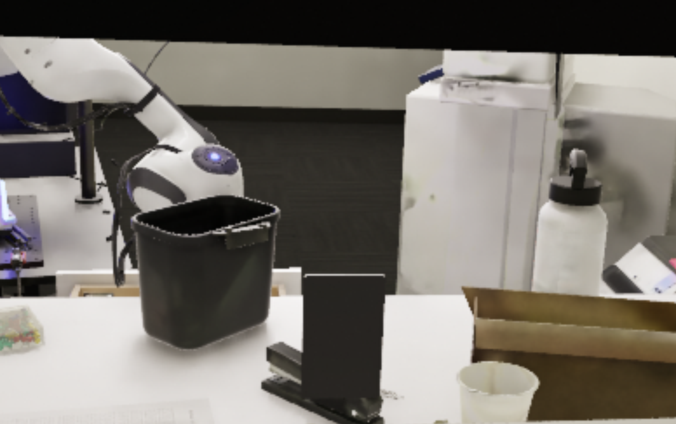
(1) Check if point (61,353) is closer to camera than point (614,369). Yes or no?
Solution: No.
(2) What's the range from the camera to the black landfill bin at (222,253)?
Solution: Somewhere near 132.8 centimetres.
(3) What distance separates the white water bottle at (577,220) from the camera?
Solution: Around 129.5 centimetres.
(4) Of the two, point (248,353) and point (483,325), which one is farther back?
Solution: Probably point (248,353).
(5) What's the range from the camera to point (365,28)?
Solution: Around 81.6 centimetres.
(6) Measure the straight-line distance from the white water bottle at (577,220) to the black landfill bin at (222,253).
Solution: That's roughly 46.4 centimetres.
